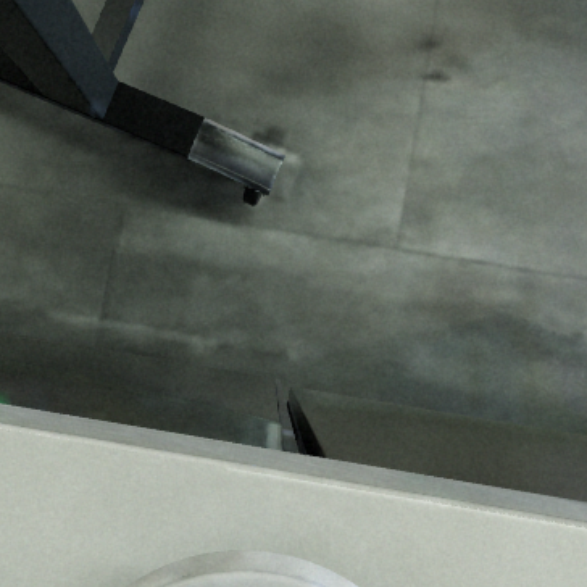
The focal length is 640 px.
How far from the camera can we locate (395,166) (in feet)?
3.521

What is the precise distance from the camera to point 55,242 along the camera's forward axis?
104.3 centimetres

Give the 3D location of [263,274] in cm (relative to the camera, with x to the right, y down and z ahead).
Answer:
(-5.0, -2.8, 104.9)

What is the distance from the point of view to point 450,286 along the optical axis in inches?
41.64

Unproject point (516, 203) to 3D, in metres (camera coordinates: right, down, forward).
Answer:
(0.364, -0.143, 1.074)

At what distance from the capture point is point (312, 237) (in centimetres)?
105.8

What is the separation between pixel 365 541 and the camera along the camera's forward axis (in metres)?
0.178

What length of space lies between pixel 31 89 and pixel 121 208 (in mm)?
218

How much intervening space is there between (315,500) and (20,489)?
3.35 inches

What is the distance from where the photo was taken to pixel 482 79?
3.582 feet

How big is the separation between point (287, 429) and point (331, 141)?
2.663ft

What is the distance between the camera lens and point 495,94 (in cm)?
109.0

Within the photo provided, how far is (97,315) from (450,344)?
0.582 meters

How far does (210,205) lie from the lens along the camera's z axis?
1057 millimetres

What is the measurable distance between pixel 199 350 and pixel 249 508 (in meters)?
0.869

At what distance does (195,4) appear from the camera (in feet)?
3.571

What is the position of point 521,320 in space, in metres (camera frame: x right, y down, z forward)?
(0.371, 0.046, 1.056)
